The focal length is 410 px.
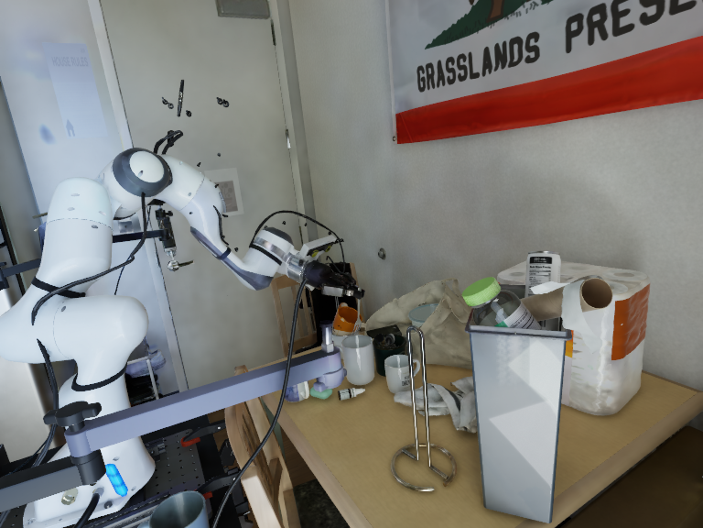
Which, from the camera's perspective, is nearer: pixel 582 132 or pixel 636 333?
pixel 636 333

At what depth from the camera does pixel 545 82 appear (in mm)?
1194

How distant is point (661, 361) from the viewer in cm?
108.7

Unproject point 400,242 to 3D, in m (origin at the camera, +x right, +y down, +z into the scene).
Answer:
(0.240, -0.105, 2.025)

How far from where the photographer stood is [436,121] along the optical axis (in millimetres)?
1620

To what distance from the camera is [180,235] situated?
2444 mm

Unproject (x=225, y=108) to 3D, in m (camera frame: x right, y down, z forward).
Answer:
(-0.745, -0.919, 2.447)

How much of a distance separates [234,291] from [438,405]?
1.920m

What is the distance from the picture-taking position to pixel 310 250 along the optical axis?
1.124 meters

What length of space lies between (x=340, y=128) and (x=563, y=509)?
2015 mm

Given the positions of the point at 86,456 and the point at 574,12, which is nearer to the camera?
the point at 86,456

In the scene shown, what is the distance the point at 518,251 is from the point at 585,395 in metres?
0.576

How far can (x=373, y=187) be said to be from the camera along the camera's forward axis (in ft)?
7.016

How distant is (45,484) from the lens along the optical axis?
33.7cm

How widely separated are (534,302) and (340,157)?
6.184 ft

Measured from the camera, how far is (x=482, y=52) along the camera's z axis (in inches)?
53.62

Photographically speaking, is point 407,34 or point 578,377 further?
point 407,34

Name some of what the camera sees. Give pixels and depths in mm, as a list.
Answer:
- metal bin (505, 390): 655 mm
- metal stand (429, 460): 832 mm
- green lid (481, 293): 639 mm
